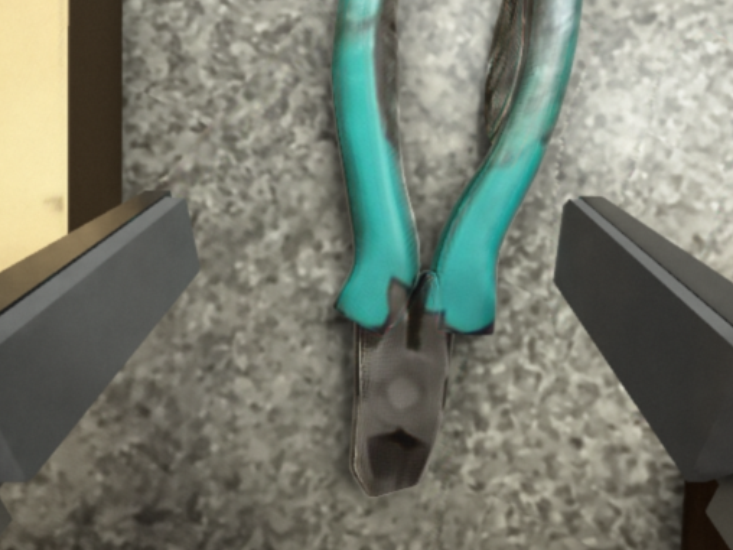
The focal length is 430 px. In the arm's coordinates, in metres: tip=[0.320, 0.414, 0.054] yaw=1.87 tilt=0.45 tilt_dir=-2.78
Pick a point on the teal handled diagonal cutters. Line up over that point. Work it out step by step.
Teal handled diagonal cutters: at (393, 394)
Going straight down, the gripper lands at: (384, 239)
Error right in the image ≈ 0.002 m
Error up in the image ≈ -0.039 m
Image right, in the arm's axes = (cos(yaw), sin(yaw)) = (cos(1.87), sin(1.87)) = (-0.295, 0.956)
Image up, in the arm's axes = (-sin(yaw), cos(yaw)) = (-0.956, -0.295)
Move = error right × image right + error up × image up = 0.002 × (-0.295, 0.956) + (-0.039) × (-0.956, -0.295) = (0.037, 0.013) m
Target = tip + move = (0.320, 0.414) + (0.037, 0.013) = (0.357, 0.427) m
Length of the move = √(0.037² + 0.013²) = 0.039 m
Already lined up (within 0.02 m)? 0.039 ≥ 0.02, so no
